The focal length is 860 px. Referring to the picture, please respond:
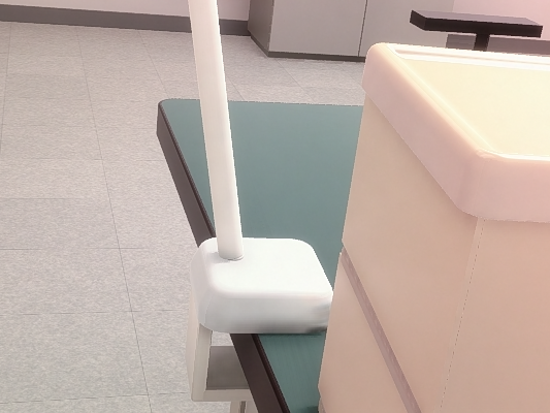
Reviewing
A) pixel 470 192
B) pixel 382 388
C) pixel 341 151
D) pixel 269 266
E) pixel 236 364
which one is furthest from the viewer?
pixel 341 151

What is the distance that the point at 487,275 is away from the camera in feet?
0.773

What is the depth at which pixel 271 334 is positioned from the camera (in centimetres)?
45.0

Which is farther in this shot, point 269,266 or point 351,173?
point 351,173

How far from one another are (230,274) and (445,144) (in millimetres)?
232

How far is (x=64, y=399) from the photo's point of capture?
62.13 inches

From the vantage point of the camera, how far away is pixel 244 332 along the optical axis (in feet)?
1.467

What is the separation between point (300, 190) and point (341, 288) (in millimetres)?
274

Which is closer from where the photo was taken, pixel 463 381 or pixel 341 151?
pixel 463 381

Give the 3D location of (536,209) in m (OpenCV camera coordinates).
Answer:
(0.069, 0.001, 0.227)

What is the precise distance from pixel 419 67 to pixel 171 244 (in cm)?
191.4

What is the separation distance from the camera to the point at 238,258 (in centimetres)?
47.3

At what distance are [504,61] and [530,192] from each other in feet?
0.410

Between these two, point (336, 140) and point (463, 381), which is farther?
point (336, 140)

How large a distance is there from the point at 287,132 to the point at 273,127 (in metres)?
0.016

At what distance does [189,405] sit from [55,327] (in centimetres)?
36.7

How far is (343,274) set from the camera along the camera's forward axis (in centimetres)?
36.3

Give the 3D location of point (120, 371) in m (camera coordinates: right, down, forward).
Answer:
(-0.299, 0.318, 1.676)

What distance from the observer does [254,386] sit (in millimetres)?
442

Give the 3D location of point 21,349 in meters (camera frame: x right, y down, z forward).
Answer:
(-0.498, 0.281, 1.704)

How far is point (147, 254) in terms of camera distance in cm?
213.1

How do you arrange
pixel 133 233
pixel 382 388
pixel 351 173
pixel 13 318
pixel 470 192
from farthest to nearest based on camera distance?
1. pixel 133 233
2. pixel 13 318
3. pixel 351 173
4. pixel 382 388
5. pixel 470 192

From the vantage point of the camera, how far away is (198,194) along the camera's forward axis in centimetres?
60.6
